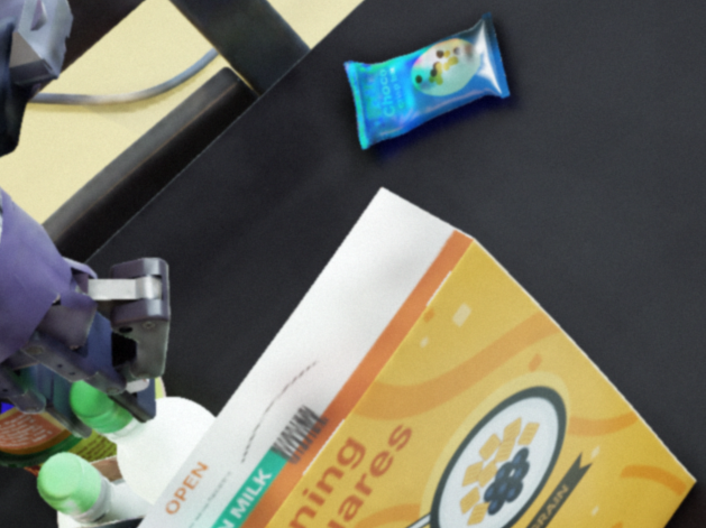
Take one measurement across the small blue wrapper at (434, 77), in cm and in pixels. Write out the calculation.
True size ≈ 8.0 cm
Opposite edges: (354, 105), (500, 55)
Size in the image = √((500 - 354)² + (105 - 55)²) = 154 px
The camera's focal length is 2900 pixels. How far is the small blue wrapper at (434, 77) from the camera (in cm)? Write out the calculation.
Depth = focal length · true size / size in the image = 2900 · 8.0 / 154 = 150.6 cm
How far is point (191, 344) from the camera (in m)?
1.513
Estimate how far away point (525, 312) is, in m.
1.163
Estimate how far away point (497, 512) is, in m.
1.229
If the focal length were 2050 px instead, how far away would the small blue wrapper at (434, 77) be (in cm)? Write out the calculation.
Depth = focal length · true size / size in the image = 2050 · 8.0 / 154 = 106.5 cm
